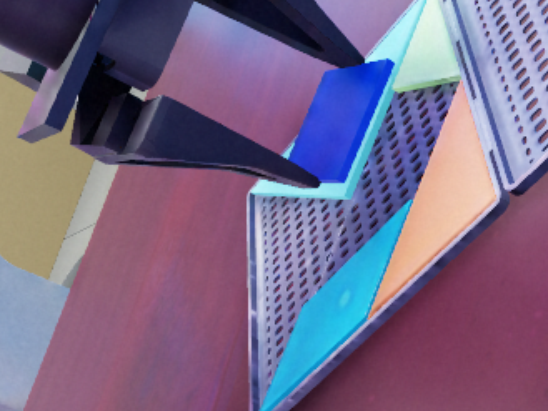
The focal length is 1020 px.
Input: depth of pixel column 385, row 217
(Unit: mm) Leave out the unit.
Output: 390
Input: Could you work out the distance between the orange triangle located at column 447, row 183 and the small yellow-green triangle located at column 430, row 49 (mm)? Leave out the unit.
Output: 77
Input: Measure the perforated tray located at column 487, row 85 to the blue parallelogram located at column 352, row 290, straight line. (Unit: mm) Leave out the unit.
Output: 91
